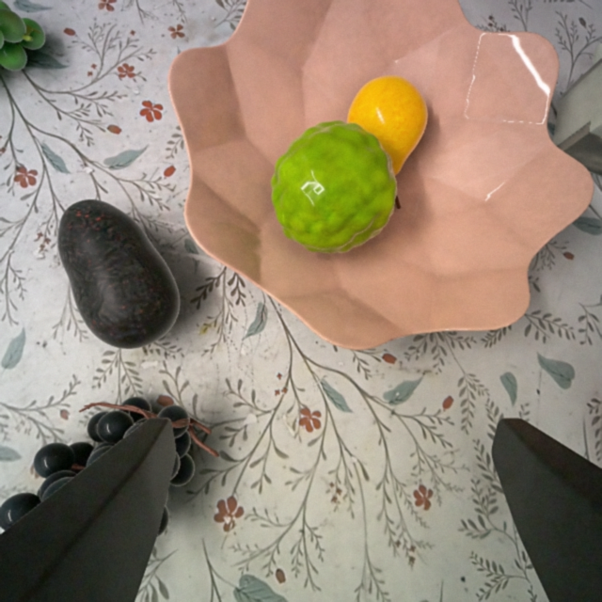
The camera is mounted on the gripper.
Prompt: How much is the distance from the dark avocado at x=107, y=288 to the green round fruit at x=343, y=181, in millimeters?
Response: 137 mm

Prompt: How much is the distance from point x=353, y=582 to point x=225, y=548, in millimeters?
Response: 83 mm

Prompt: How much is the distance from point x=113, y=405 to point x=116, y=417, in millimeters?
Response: 20 mm

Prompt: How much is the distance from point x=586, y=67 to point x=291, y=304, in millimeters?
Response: 339 mm

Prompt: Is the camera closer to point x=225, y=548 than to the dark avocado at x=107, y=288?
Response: No

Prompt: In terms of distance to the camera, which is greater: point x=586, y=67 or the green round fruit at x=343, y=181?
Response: Point x=586, y=67

